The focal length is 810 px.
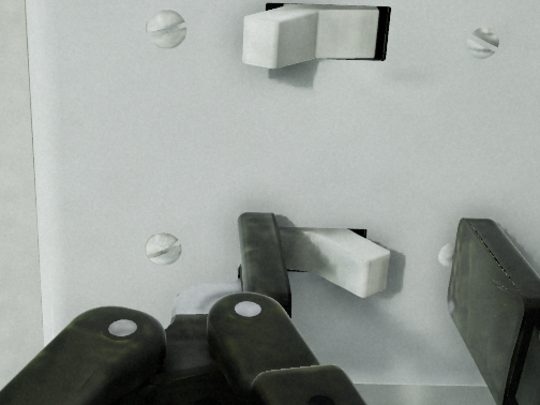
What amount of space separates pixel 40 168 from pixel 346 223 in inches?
2.50

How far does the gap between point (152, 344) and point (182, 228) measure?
0.185ft

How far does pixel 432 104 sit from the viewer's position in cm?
16.0

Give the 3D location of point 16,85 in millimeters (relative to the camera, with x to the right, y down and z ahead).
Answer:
(-50, -23, 158)

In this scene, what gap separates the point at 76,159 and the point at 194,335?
53mm

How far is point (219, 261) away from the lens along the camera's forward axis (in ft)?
0.560

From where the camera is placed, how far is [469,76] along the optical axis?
6.24 inches

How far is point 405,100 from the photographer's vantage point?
15.9cm

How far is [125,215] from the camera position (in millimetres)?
165

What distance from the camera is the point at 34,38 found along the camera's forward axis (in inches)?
5.99

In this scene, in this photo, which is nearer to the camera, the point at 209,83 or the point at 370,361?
the point at 209,83

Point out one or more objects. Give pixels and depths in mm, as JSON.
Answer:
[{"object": "light switch", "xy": [296, 30], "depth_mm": 145}]

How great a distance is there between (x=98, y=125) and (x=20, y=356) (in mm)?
60

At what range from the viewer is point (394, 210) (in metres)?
0.168

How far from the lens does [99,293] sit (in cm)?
17.2

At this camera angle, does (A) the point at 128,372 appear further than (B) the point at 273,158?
No

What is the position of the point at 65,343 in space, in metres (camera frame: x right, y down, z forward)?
(-0.028, 0.019, 0.110)

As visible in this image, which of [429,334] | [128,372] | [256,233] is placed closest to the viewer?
[128,372]
